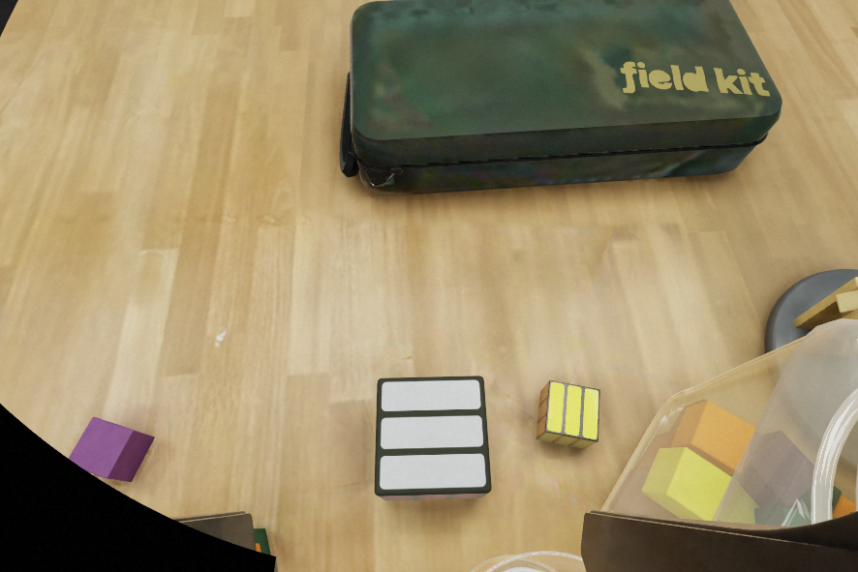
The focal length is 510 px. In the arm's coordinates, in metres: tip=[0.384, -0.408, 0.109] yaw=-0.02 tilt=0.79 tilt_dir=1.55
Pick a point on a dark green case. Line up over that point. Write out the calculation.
Dark green case: at (422, 57)
Spot straight below the gripper: (426, 527)
Error right in the image ~ -0.004 m
Error up in the image ~ 0.287 m
Image right, in the arm's axes = (cos(yaw), sin(yaw)) = (cos(-0.02), sin(-0.02)) = (1.000, -0.020)
Image up, in the arm's axes = (-sin(yaw), cos(yaw)) = (0.020, 1.000)
Move = error right * image right + error up * image up = -0.004 * (1.000, -0.020) + 0.287 * (0.020, 1.000) = (0.002, 0.287) m
New position = tip + move = (0.384, -0.408) + (0.002, 0.287) = (0.386, -0.121) m
Length of the move = sqrt(0.002**2 + 0.287**2) = 0.287 m
Lined up before moving (within 0.02 m)? 0.287 >= 0.02, so no
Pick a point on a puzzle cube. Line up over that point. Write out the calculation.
Puzzle cube: at (448, 451)
Spot straight below the gripper: (426, 527)
Error right in the image ~ 0.011 m
Error up in the image ~ 0.032 m
Image right, in the arm's axes = (cos(yaw), sin(yaw)) = (cos(-0.02), sin(-0.02)) = (1.000, -0.020)
Image up, in the arm's axes = (-sin(yaw), cos(yaw)) = (0.020, 1.000)
Move = error right * image right + error up * image up = 0.011 * (1.000, -0.020) + 0.032 * (0.020, 1.000) = (0.012, 0.032) m
New position = tip + move = (0.384, -0.408) + (0.012, 0.032) = (0.396, -0.376) m
Length of the move = sqrt(0.012**2 + 0.032**2) = 0.034 m
Lined up before moving (within 0.02 m)? 0.034 >= 0.02, so no
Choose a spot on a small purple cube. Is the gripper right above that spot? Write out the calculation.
Small purple cube: at (100, 446)
Spot straight below the gripper: (426, 527)
Error right in the image ~ -0.176 m
Error up in the image ~ 0.038 m
Image right, in the arm's axes = (cos(yaw), sin(yaw)) = (cos(-0.02), sin(-0.02)) = (1.000, -0.020)
Image up, in the arm's axes = (-sin(yaw), cos(yaw)) = (0.020, 1.000)
Move = error right * image right + error up * image up = -0.176 * (1.000, -0.020) + 0.038 * (0.020, 1.000) = (-0.175, 0.042) m
New position = tip + move = (0.384, -0.408) + (-0.175, 0.042) = (0.209, -0.366) m
Length of the move = sqrt((-0.175)**2 + 0.042**2) = 0.180 m
Lined up (within 0.02 m)? 0.180 >= 0.02, so no
